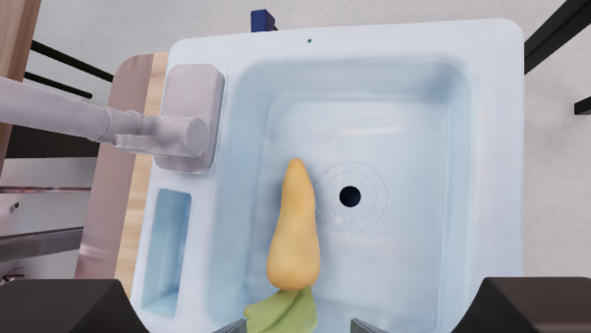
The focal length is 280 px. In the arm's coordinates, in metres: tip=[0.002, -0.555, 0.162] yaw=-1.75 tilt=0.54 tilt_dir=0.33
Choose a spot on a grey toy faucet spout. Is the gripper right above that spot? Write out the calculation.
Grey toy faucet spout: at (56, 118)
Going straight down, the gripper lands at: (330, 271)
Offset right in the image ≈ -0.106 m
Offset up in the image ≈ 0.102 m
Image right, in the arm's axes = (cos(yaw), sin(yaw)) = (cos(-1.75), sin(-1.75)) = (-0.178, -0.984)
Image up, in the arm's axes = (-sin(yaw), cos(yaw)) = (0.984, -0.178)
Move = offset right · image right + offset up · image up = -0.106 · (-0.178, -0.984) + 0.102 · (0.984, -0.178) = (0.119, 0.086) m
Goal = tip + move = (0.002, -0.555) + (0.119, 0.086) = (0.121, -0.469) m
Distance to move = √(0.119² + 0.086²) = 0.147 m
Lined up (within 0.02 m)? 0.147 ≥ 0.02, so no
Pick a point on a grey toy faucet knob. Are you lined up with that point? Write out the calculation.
Grey toy faucet knob: at (160, 129)
Going straight down, the gripper lands at: (330, 271)
Offset right in the image ≈ -0.084 m
Offset up in the image ≈ 0.105 m
Image right, in the arm's axes = (cos(yaw), sin(yaw)) = (cos(-1.75), sin(-1.75)) = (-0.178, -0.984)
Image up, in the arm's axes = (-sin(yaw), cos(yaw)) = (0.984, -0.178)
Move = offset right · image right + offset up · image up = -0.084 · (-0.178, -0.984) + 0.105 · (0.984, -0.178) = (0.118, 0.064) m
Goal = tip + move = (0.002, -0.555) + (0.118, 0.064) = (0.120, -0.491) m
Distance to move = √(0.118² + 0.064²) = 0.134 m
Lined up (within 0.02 m)? 0.134 ≥ 0.02, so no
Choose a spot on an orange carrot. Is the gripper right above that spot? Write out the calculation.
Orange carrot: at (300, 313)
Going straight down, the gripper lands at: (330, 271)
Offset right in the image ≈ -0.012 m
Offset up in the image ≈ -0.015 m
Image right, in the arm's axes = (cos(yaw), sin(yaw)) = (cos(-1.75), sin(-1.75)) = (-0.178, -0.984)
Image up, in the arm's axes = (-sin(yaw), cos(yaw)) = (0.984, -0.178)
Move = offset right · image right + offset up · image up = -0.012 · (-0.178, -0.984) + (-0.015) · (0.984, -0.178) = (-0.013, 0.014) m
Goal = tip + move = (0.002, -0.555) + (-0.013, 0.014) = (-0.011, -0.541) m
Distance to move = √((-0.013)² + 0.014²) = 0.019 m
Lined up (within 0.02 m)? 0.019 < 0.02, so yes
